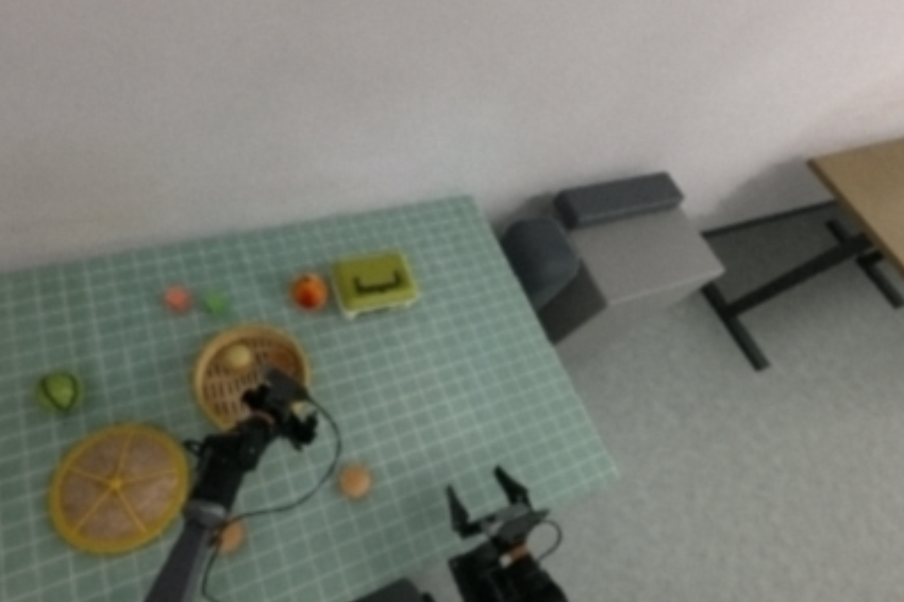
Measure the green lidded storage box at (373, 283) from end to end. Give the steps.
Actual size ≈ 18.0 cm
Edge pixels: (334, 292), (410, 276)
Apparent size = √((410 - 334)² + (292 - 276)²) = 78 px
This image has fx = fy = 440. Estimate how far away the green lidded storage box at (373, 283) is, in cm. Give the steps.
Distance = focal length · actual size / apparent size = 440 · 18.0 / 78 = 101.5 cm
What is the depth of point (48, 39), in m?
0.59
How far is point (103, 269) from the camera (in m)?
0.96
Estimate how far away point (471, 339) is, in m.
1.08
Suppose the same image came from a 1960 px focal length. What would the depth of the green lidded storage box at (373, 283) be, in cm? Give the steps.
Distance = focal length · actual size / apparent size = 1960 · 18.0 / 78 = 452.3 cm
